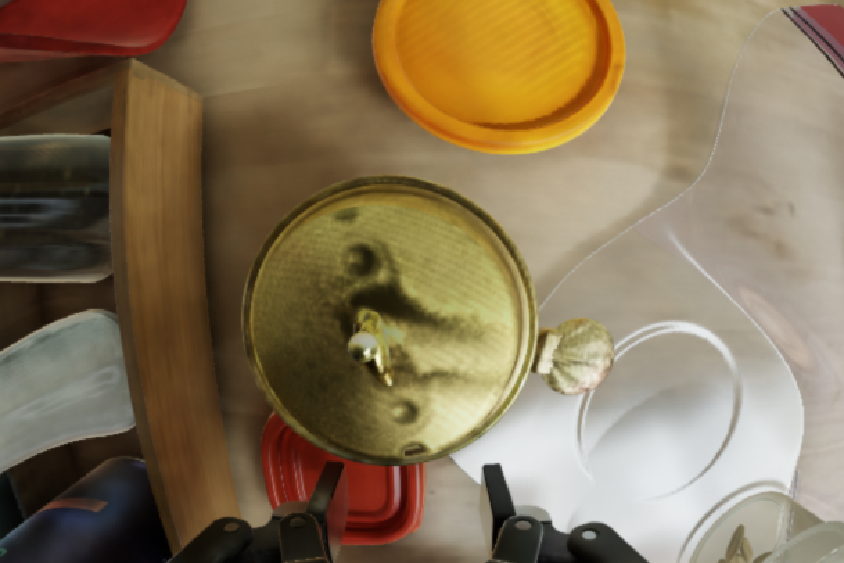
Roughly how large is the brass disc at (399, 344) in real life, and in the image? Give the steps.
True size ≈ 5.9 cm
Opposite edges: (291, 235), (479, 424)
Size in pixels = sqrt((479 - 291)^2 + (424 - 235)^2) = 267 px
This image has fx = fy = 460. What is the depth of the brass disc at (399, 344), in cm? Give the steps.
Distance from the camera = focal length * true size / size in pixels = 460 * 5.9 / 267 = 10.2 cm
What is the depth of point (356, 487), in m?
0.18
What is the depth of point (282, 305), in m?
0.10
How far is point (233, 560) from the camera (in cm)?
11.3
